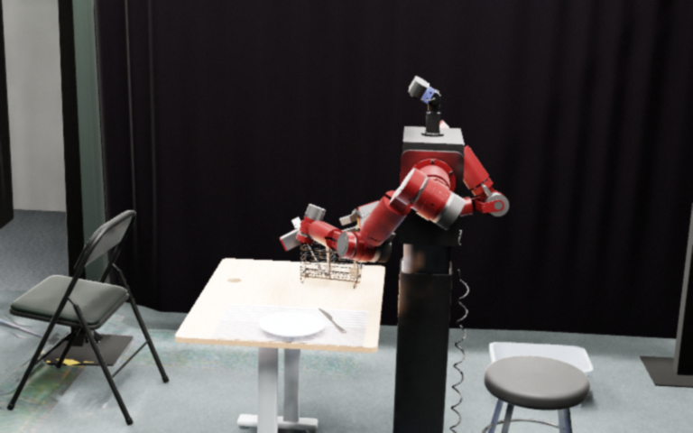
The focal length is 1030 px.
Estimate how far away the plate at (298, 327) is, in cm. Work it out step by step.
True span ≈ 20.0 cm
Opposite edges: (259, 324), (325, 324)
Apparent span = 325 − 259 = 66 px
Depth = focal length × true span ÷ apparent span = 1030 × 20.0 ÷ 66 = 312.1 cm
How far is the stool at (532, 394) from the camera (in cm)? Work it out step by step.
True span ≈ 31.3 cm
Opposite edges: (490, 394), (589, 394)
Apparent span = 589 − 490 = 99 px
Depth = focal length × true span ÷ apparent span = 1030 × 31.3 ÷ 99 = 325.6 cm
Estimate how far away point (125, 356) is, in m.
4.50
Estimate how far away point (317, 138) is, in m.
4.38
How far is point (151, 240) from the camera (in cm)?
453.4
